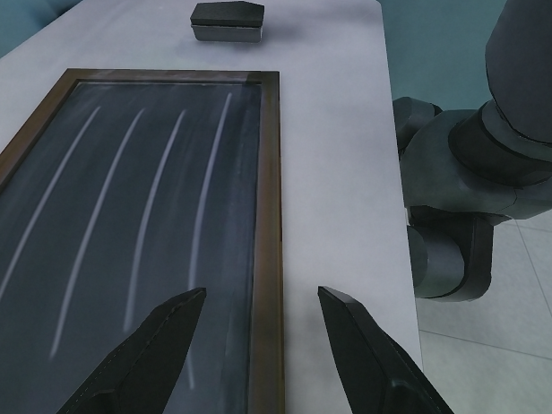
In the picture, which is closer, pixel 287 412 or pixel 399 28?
pixel 287 412

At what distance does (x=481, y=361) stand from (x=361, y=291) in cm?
112.9

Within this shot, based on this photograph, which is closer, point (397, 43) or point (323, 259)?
point (323, 259)

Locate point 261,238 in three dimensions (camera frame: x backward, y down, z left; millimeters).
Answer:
(-150, 28, 13)

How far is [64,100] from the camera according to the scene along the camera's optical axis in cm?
21.3

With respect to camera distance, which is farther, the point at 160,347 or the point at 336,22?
the point at 336,22

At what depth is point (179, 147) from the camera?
0.625 ft

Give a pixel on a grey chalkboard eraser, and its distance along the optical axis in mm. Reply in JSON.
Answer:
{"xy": [224, 15], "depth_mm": 259}

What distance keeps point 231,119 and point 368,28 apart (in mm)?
321

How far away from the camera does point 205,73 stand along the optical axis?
0.783 ft

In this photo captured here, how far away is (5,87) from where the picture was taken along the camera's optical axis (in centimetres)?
22.6

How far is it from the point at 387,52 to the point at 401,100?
25.5cm

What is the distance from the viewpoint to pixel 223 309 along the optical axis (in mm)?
130

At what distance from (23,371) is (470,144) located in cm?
41.4

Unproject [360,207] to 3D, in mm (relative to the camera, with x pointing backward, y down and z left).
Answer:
(-172, 1, -83)

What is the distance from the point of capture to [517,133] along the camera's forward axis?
13.3 cm

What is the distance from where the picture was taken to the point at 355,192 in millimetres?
179

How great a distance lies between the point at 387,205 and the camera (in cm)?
17.4
